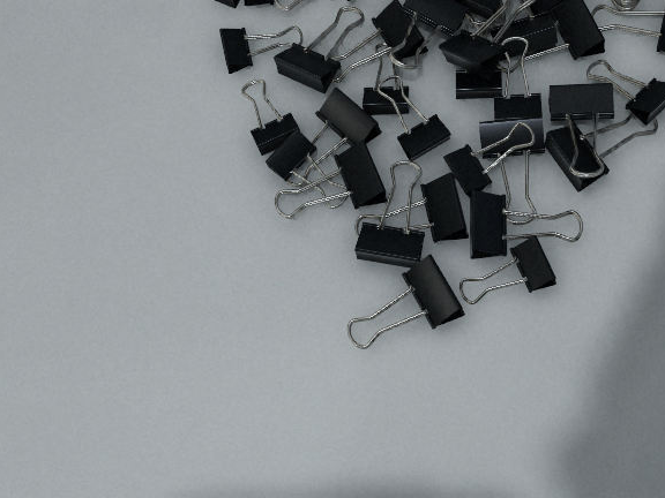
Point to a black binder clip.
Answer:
[344, 117]

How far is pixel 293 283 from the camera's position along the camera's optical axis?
43.2cm

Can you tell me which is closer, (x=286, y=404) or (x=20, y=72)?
(x=286, y=404)

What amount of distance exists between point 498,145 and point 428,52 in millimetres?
57

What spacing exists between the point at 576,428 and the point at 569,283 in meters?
0.056

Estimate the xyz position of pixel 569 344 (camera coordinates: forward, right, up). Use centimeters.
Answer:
(40.7, 8.9, -3.6)

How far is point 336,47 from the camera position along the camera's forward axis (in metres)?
0.466

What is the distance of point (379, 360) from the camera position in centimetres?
41.5

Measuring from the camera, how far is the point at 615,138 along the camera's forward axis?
0.437 meters

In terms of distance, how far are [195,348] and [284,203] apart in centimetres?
7.0

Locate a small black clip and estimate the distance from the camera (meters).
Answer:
[416,146], 0.439 meters

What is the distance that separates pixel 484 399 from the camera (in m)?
0.403

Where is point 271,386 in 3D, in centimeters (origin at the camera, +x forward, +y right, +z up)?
(41.7, -2.3, -5.3)

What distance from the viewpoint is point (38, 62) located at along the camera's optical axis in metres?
0.491

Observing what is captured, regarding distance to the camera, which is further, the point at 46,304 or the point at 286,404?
the point at 46,304

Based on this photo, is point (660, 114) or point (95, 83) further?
point (95, 83)

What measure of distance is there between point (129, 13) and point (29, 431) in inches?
7.63

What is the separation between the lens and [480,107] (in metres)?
0.451

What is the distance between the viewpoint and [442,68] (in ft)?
1.510
